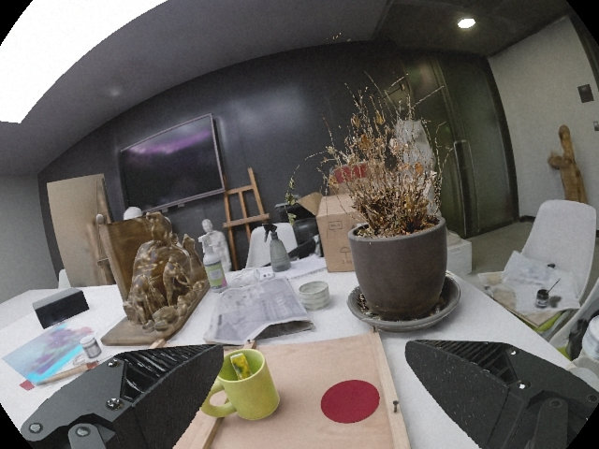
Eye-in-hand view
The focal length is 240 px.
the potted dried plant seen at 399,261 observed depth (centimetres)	41.8
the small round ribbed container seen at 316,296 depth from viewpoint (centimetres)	60.7
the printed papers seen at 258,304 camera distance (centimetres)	69.3
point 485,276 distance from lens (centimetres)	92.4
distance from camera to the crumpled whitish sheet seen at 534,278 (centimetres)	70.9
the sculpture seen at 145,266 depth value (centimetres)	69.6
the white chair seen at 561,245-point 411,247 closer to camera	point 411,247
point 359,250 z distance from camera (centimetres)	47.5
